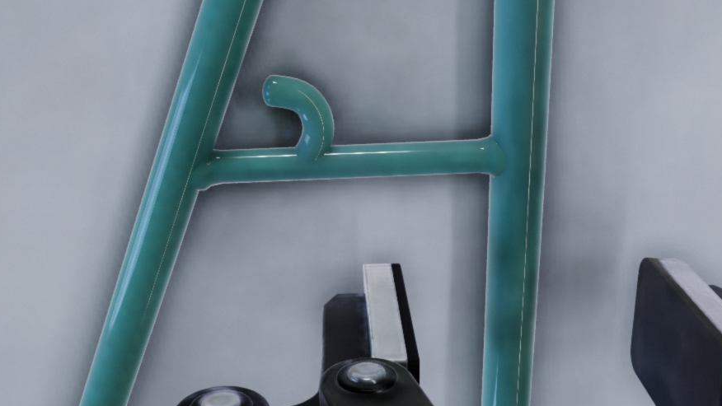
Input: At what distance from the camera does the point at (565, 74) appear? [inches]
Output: Around 6.1 in
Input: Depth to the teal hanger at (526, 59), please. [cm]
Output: Around 14.3 cm
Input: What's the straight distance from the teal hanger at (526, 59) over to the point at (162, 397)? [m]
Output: Around 0.096 m
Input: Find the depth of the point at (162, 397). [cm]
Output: Around 18.1 cm
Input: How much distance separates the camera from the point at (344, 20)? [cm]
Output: Around 14.8 cm
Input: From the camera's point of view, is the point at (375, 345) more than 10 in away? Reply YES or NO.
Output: NO
